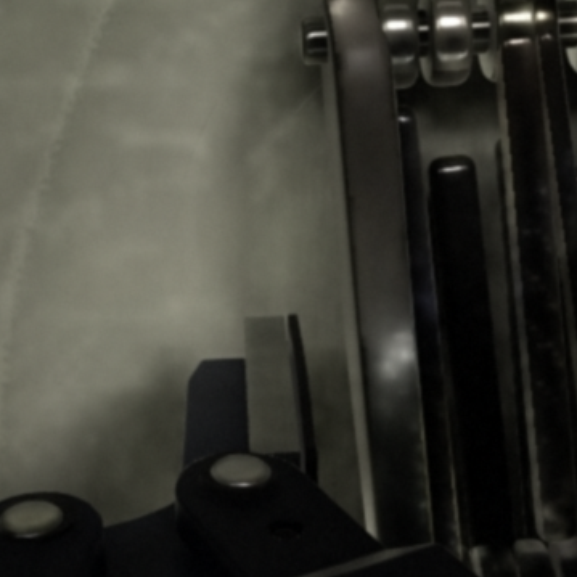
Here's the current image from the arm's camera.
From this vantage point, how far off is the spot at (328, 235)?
18.9 centimeters
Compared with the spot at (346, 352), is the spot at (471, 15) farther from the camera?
nope
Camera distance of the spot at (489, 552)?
17.5 centimeters
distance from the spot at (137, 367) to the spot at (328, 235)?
3.5 centimeters
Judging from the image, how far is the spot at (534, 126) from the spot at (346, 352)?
4.9 centimeters
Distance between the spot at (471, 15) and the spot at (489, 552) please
7.0 centimeters
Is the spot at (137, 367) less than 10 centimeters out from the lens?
nope
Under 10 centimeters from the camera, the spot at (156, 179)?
nope
